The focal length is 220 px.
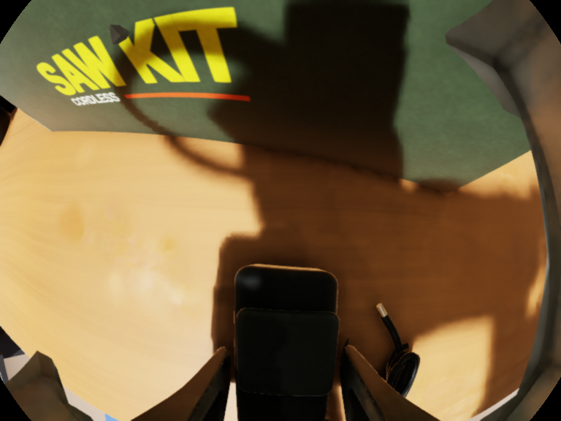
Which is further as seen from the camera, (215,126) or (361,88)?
(215,126)

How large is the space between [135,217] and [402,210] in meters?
0.15

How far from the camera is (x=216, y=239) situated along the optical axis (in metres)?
0.11

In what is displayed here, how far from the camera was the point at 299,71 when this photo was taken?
6.2 centimetres

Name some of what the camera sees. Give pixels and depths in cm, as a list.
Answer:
- black charger (287, 378): 6.4 cm

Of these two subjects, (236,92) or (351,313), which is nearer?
(236,92)

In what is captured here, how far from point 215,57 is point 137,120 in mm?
82

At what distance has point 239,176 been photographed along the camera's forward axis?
0.388 feet

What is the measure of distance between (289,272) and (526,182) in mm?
230

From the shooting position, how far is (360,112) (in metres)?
0.07

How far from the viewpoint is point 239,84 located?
0.07 meters

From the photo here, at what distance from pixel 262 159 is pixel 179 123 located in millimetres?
51

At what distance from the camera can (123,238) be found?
112 millimetres

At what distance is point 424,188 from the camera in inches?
4.53

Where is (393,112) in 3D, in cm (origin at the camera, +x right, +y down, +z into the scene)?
(4.0, -3.5, 6.8)

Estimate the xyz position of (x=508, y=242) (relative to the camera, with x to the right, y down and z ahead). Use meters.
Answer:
(0.171, 0.024, 0.106)

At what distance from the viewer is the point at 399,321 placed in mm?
100
